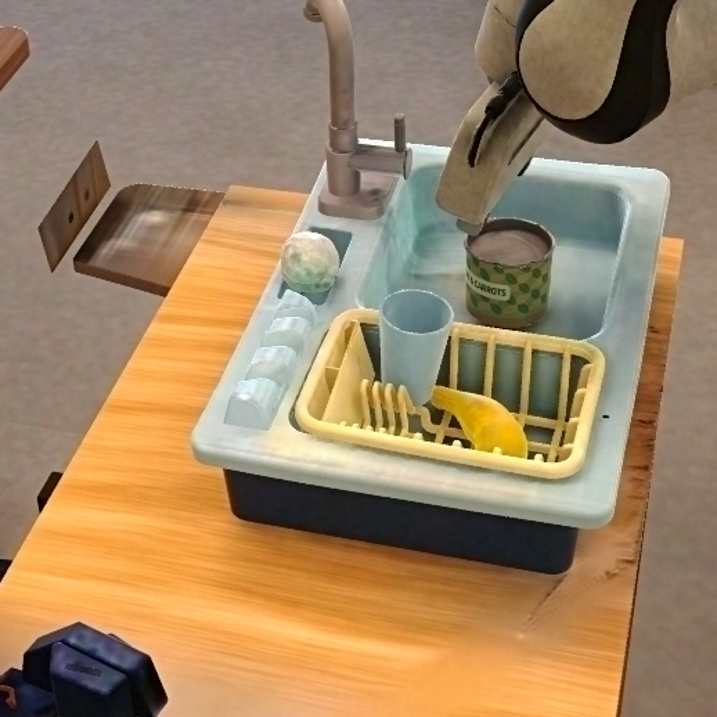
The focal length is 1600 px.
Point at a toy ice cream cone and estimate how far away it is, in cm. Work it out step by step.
Position in the image: (303, 273)
Opposite edges: (309, 232), (309, 292)
Apparent size = 292 - 232 = 60 px
Physical size ≈ 4.4 cm
Depth = focal length · physical size / apparent size = 1600 · 4.4 / 60 = 117.3 cm
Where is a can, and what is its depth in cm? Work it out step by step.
Position in the image: (487, 288)
Opposite edges: (465, 289), (550, 292)
Apparent size = √((550 - 465)² + (292 - 289)²) = 85 px
Physical size ≈ 6.3 cm
Depth = focal length · physical size / apparent size = 1600 · 6.3 / 85 = 118.6 cm
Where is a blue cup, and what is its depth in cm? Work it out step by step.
Position in the image: (407, 363)
Opposite edges: (380, 338), (442, 355)
Apparent size = √((442 - 380)² + (355 - 338)²) = 64 px
Physical size ≈ 4.2 cm
Depth = focal length · physical size / apparent size = 1600 · 4.2 / 64 = 105.0 cm
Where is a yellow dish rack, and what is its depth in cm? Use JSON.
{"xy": [328, 378], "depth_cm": 106.3}
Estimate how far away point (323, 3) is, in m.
1.16
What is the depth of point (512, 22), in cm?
102.7
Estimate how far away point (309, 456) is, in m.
1.00
